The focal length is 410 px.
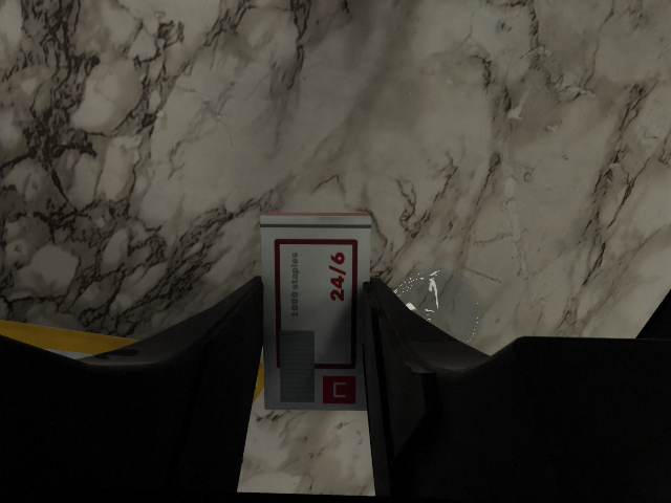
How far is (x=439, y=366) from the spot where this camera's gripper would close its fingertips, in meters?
0.08

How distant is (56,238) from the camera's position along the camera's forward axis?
211mm

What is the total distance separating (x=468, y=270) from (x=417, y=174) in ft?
0.23

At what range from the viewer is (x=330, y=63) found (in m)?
0.21

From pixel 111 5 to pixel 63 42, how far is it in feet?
0.09

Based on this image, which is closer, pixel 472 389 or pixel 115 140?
pixel 472 389

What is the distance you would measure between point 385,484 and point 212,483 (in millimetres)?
38

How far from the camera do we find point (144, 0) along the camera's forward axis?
190 millimetres

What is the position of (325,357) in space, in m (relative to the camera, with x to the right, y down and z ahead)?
(-0.003, 0.037, 0.143)

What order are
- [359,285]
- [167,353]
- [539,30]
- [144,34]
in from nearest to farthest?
[167,353] → [359,285] → [144,34] → [539,30]

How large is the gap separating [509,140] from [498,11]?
68 mm

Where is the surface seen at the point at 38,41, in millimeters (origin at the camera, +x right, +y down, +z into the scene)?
(-134, -95, 187)

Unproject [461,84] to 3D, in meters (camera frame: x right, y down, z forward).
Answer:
(0.069, -0.091, 0.227)

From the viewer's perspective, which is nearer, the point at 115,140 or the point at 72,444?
the point at 72,444

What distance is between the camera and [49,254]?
0.698ft

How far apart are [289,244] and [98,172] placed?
0.13m

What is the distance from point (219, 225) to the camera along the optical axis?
22.4 cm

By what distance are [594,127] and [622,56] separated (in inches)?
1.60

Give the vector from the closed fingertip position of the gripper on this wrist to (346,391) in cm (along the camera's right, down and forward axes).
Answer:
(1.0, 4.2, 0.2)

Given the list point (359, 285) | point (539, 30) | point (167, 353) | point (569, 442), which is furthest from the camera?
point (539, 30)

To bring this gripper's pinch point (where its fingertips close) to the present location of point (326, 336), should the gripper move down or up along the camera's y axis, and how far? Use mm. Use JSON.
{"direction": "down", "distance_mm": 22}

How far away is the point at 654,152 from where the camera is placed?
0.26 metres

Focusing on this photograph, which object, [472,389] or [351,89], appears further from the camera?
[351,89]

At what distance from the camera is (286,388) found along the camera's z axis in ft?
0.47

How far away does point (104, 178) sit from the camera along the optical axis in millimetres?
208

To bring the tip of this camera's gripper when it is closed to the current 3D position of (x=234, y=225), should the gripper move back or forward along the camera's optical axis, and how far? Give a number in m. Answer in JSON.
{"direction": "forward", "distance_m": 0.082}

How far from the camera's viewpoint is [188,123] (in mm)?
207
